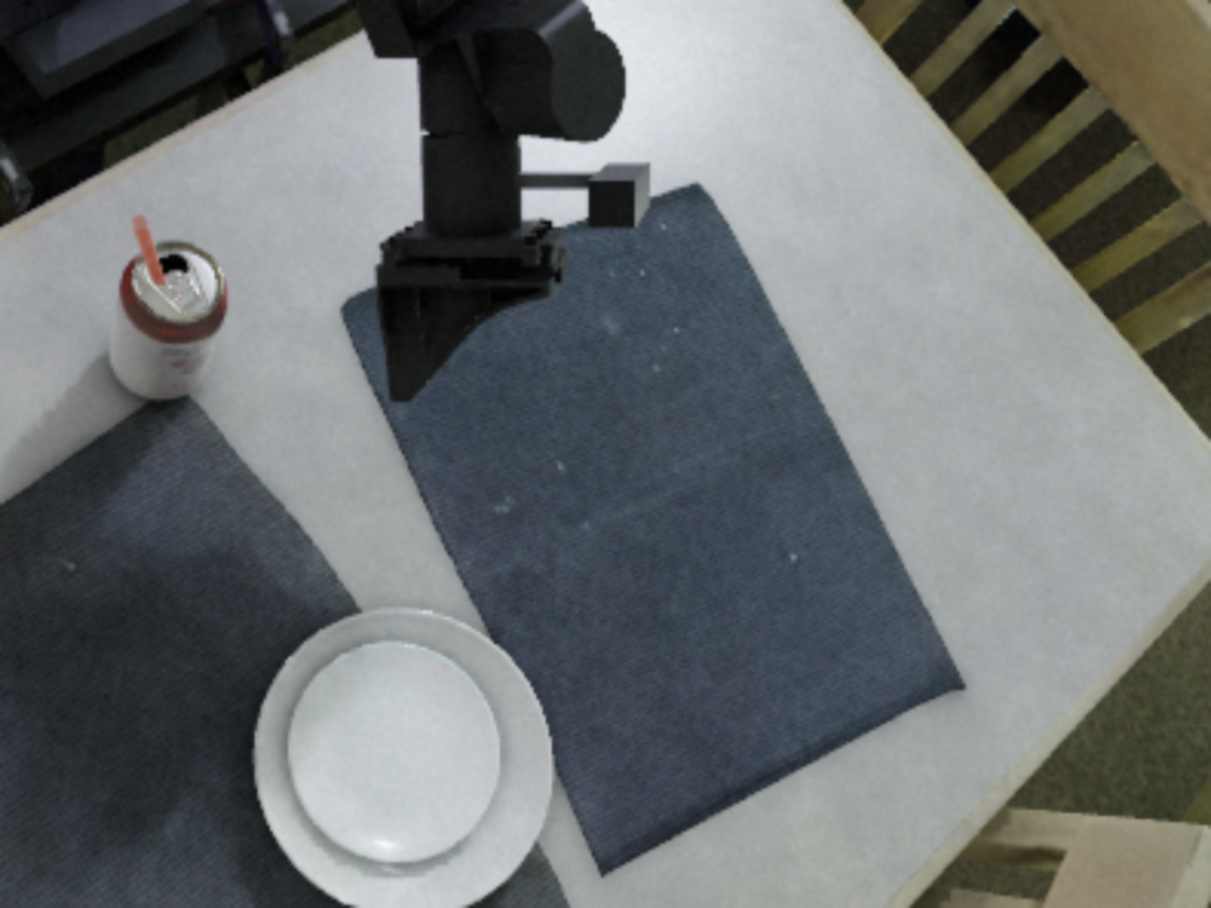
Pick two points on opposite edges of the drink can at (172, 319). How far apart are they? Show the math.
Actual span ≈ 6.3 cm
Edges: (116, 310), (220, 328)
Span in the image = √((220 - 116)² + (328 - 310)²) = 106 px
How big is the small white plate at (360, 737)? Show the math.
Actual span ≈ 13.9 cm
Edges: (393, 641), (393, 861)
Span in the image = 861 - 641 = 220 px
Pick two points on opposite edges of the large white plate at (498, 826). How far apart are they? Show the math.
Actual span ≈ 19.5 cm
Edges: (254, 762), (551, 762)
Span in the image = 551 - 254 = 297 px
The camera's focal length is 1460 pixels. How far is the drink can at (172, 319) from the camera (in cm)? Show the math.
Depth = focal length × actual span / span in the image = 1460 × 6.3 / 106 = 86.8 cm
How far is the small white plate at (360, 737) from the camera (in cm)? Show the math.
Depth = focal length × actual span / span in the image = 1460 × 13.9 / 220 = 92.2 cm
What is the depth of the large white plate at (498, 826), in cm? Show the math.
Depth = focal length × actual span / span in the image = 1460 × 19.5 / 297 = 95.9 cm
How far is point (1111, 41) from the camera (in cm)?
122.9
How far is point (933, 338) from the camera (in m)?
1.18
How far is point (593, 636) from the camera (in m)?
1.01
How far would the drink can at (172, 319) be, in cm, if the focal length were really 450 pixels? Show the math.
Depth = focal length × actual span / span in the image = 450 × 6.3 / 106 = 26.7 cm
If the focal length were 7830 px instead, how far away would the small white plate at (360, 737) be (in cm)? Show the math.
Depth = focal length × actual span / span in the image = 7830 × 13.9 / 220 = 494.7 cm
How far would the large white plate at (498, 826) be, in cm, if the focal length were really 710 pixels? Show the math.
Depth = focal length × actual span / span in the image = 710 × 19.5 / 297 = 46.6 cm
